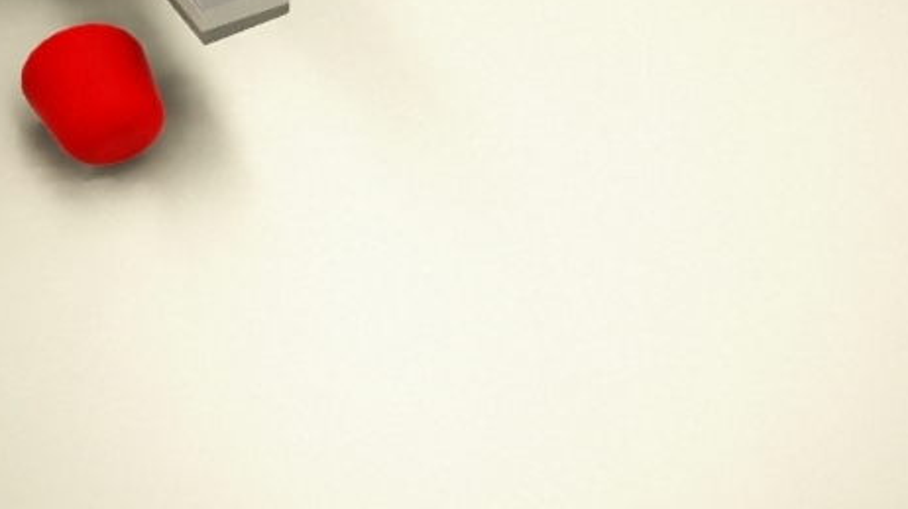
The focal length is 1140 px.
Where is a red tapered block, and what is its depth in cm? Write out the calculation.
Position in the image: (111, 91)
Opposite edges: (62, 29), (127, 160)
Size in the image = sqrt((127 - 62)^2 + (160 - 29)^2) = 146 px
Real size: about 4.0 cm
Distance = focal length * real size / size in the image = 1140 * 4.0 / 146 = 31.2 cm
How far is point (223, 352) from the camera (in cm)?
30.2
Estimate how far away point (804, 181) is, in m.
0.37
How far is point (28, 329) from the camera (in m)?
0.30
